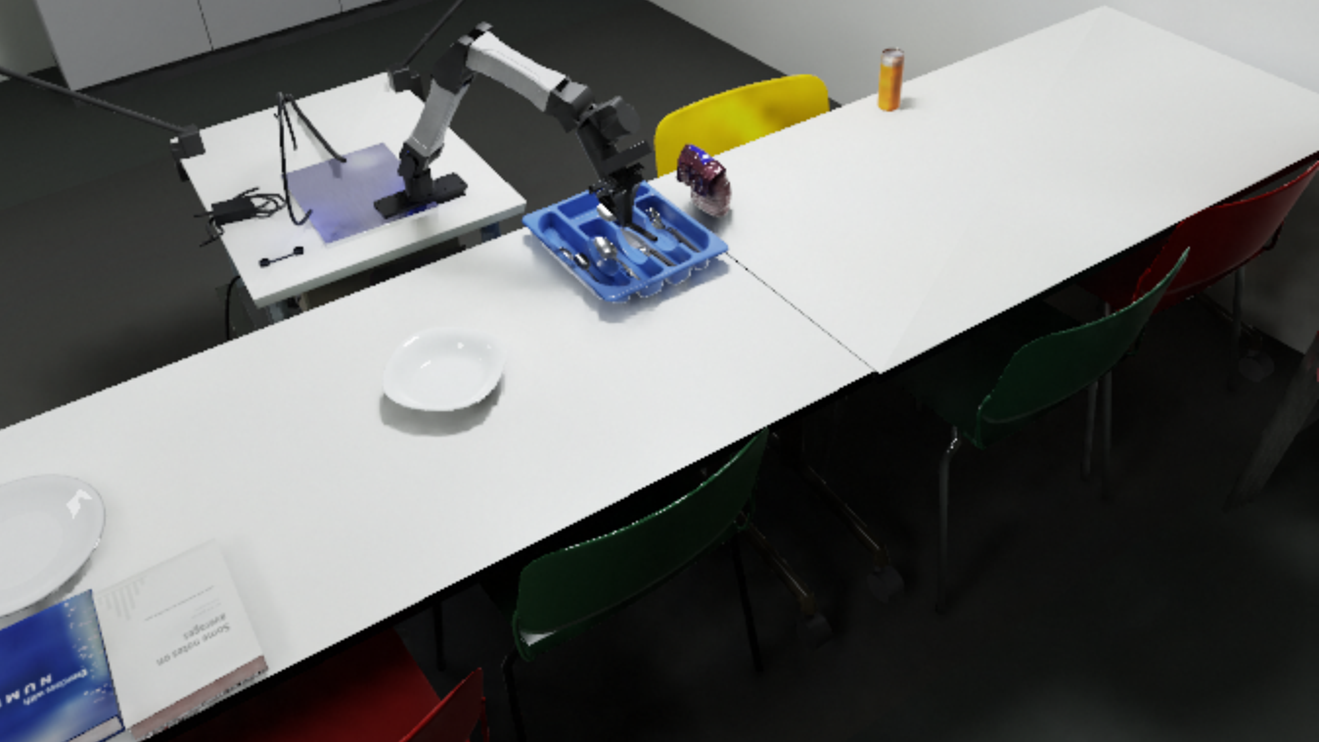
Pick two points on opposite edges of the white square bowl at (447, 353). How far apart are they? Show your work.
Actual size ≈ 21.1 cm
Edge pixels: (383, 369), (502, 369)
Size in pixels = 502 − 383 = 119 px
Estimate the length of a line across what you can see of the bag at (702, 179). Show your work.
Actual size ≈ 14.8 cm
Edge pixels: (679, 155), (729, 206)
Size in pixels = √((729 − 679)² + (206 − 155)²) = 71 px
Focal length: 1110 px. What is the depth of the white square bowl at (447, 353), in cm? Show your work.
Distance = focal length × actual size ÷ size in pixels = 1110 × 21.1 ÷ 119 = 196.8 cm
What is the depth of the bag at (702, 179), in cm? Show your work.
Distance = focal length × actual size ÷ size in pixels = 1110 × 14.8 ÷ 71 = 231.4 cm
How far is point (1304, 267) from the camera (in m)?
2.781
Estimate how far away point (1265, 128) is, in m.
2.416
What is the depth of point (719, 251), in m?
2.134
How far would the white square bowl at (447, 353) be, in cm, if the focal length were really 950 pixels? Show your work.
Distance = focal length × actual size ÷ size in pixels = 950 × 21.1 ÷ 119 = 168.4 cm
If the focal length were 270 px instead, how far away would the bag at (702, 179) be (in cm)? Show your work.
Distance = focal length × actual size ÷ size in pixels = 270 × 14.8 ÷ 71 = 56.3 cm
